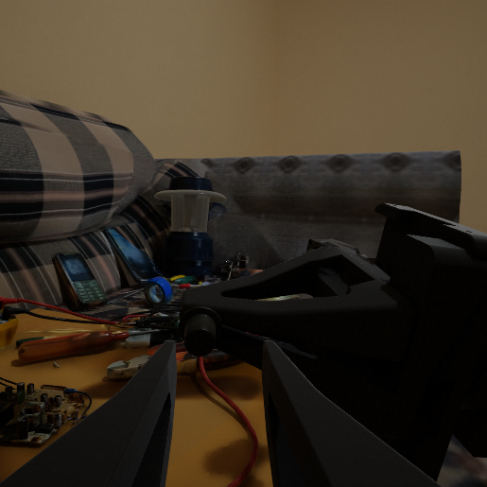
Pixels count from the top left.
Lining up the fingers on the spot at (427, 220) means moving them nine centimetres right and two centimetres up.
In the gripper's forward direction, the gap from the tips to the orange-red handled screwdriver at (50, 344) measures twenty-one centimetres.
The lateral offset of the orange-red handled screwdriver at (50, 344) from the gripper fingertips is seventeen centimetres left.
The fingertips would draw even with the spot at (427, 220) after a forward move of five centimetres.
